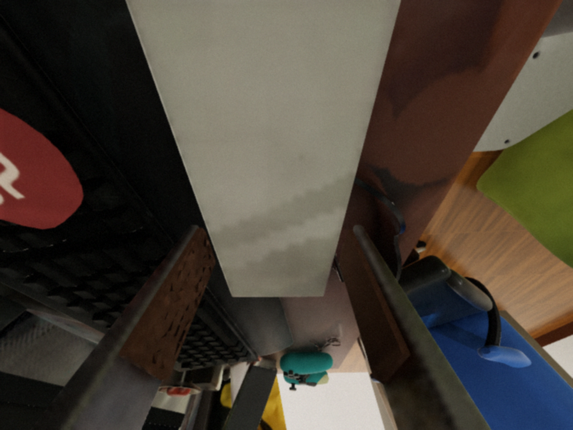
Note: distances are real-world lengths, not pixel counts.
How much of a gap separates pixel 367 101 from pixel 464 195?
137.7 cm

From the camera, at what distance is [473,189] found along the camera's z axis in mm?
958

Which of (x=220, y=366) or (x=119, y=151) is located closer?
(x=119, y=151)

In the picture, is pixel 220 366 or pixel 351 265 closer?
pixel 351 265

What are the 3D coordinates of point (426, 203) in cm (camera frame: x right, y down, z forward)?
(11.7, -1.0, 14.4)

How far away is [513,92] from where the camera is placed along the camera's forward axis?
390mm

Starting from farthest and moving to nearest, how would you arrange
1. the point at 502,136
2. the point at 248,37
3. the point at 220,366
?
the point at 502,136 > the point at 220,366 > the point at 248,37

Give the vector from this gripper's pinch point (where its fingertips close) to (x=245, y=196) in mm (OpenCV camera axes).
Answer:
(-7, -21, -36)

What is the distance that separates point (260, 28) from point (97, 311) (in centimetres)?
27.8

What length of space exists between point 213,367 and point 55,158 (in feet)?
1.48

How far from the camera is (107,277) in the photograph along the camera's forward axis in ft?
0.47

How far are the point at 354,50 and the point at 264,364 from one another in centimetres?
50.6

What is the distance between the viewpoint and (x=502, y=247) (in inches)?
48.99

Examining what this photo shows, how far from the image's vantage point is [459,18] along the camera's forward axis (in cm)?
8.1

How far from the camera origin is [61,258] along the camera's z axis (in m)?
0.12

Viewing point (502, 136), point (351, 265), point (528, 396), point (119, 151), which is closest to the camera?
point (351, 265)

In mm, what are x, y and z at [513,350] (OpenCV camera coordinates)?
(795, 474, 600)

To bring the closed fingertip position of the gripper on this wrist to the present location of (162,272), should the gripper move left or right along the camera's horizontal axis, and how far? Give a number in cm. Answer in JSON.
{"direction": "left", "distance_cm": 3.8}

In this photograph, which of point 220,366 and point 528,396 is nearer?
point 220,366

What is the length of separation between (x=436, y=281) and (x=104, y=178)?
92.8cm

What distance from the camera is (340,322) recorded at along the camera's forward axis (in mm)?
284

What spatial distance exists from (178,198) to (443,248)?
168.4cm

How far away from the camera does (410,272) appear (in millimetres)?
710

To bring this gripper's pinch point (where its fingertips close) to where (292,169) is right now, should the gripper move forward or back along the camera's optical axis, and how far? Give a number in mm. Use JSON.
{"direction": "back", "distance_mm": 41}

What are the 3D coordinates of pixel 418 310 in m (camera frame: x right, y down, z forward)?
(0.617, 0.446, 0.805)

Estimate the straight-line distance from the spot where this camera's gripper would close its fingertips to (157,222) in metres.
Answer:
0.10

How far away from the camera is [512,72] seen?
93 millimetres
